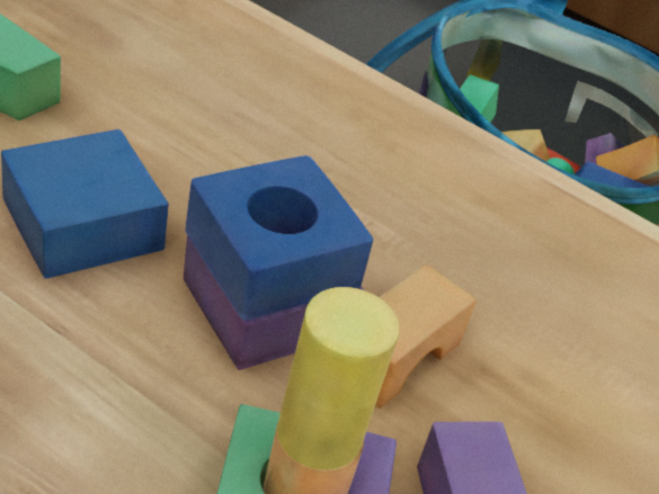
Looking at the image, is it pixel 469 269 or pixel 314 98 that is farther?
pixel 314 98

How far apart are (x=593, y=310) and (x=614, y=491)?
5.46 inches

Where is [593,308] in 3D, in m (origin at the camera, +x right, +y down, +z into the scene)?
(0.167, 0.039, 0.679)

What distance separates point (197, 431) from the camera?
0.555 metres

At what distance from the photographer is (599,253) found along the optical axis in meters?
0.720

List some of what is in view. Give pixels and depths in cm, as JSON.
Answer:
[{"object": "orange cylindrical block", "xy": [292, 485], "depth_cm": 47.2}, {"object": "purple rectangular block", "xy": [469, 475], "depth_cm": 51.7}, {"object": "yellow cylinder", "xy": [337, 415], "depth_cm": 43.3}, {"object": "blue block", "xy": [242, 236], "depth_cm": 55.7}]

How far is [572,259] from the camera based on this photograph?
2.332ft

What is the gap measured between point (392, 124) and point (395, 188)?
74 millimetres

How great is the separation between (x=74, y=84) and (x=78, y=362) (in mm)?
254

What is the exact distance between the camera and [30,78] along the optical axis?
698 millimetres

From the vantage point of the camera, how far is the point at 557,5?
1106 millimetres

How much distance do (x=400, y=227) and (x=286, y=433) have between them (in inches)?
10.69

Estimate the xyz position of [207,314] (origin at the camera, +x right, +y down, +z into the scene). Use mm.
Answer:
(-69, 38, 609)

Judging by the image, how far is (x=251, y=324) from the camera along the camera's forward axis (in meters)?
0.567

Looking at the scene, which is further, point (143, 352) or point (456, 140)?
point (456, 140)

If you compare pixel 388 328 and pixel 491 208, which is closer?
pixel 388 328

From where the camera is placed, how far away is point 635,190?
849mm

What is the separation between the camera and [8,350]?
0.571 meters
